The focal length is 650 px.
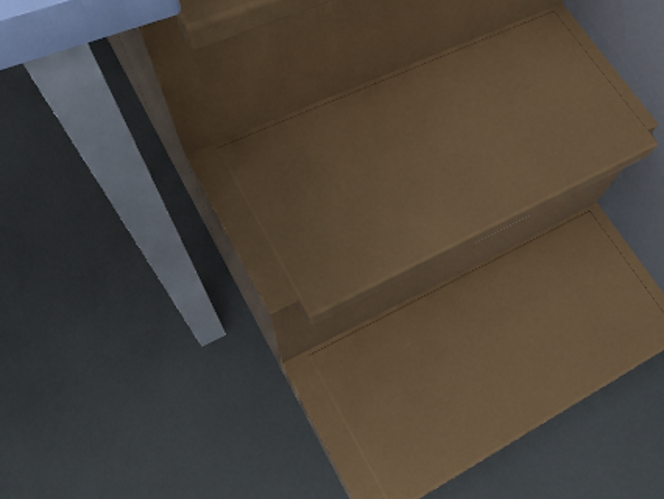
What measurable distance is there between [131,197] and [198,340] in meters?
0.413

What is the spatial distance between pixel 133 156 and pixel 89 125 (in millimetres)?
56

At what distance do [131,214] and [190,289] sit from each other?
0.208 m

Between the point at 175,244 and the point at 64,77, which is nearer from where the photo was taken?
the point at 64,77

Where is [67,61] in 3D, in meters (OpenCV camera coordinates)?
(-0.166, -0.118, 0.439)

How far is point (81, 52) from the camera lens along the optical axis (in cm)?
43.8

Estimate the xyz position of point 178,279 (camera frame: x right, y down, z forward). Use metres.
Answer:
(-0.176, 0.037, 0.769)

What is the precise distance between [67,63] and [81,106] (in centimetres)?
4.2

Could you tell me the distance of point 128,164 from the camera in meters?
0.552

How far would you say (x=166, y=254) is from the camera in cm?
70.6

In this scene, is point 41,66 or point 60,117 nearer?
point 41,66

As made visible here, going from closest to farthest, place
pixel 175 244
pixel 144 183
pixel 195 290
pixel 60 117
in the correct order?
pixel 60 117 → pixel 144 183 → pixel 175 244 → pixel 195 290

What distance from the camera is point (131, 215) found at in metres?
0.616

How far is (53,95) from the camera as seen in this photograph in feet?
1.498

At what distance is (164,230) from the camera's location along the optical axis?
2.175 feet

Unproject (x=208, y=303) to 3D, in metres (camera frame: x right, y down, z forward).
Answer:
(-0.161, 0.072, 0.866)

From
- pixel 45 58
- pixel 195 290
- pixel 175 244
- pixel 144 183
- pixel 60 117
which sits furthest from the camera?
pixel 195 290

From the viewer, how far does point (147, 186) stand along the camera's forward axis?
0.589 metres

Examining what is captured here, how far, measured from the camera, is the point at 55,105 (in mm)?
464

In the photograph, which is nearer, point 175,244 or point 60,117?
point 60,117

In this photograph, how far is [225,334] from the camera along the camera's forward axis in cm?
99.6
